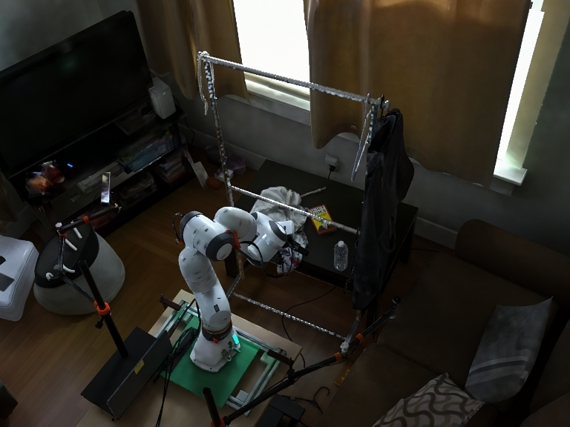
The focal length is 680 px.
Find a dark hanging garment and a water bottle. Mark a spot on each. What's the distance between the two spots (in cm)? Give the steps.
Dark hanging garment: at (381, 213), depth: about 261.5 cm
Water bottle: at (340, 256), depth: about 329.2 cm
Offset in the image plane: about 21.5 cm
Depth offset = 329.2 - 261.5 = 67.7 cm
Total distance = sqrt(offset in the image plane^2 + depth offset^2) = sqrt(21.5^2 + 67.7^2) = 71.0 cm
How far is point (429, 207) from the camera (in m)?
3.83
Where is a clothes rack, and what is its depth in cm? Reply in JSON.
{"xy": [223, 154], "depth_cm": 309.2}
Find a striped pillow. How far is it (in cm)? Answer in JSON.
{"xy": [496, 371], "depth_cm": 280.2}
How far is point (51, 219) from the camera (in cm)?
393.5
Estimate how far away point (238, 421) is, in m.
2.69
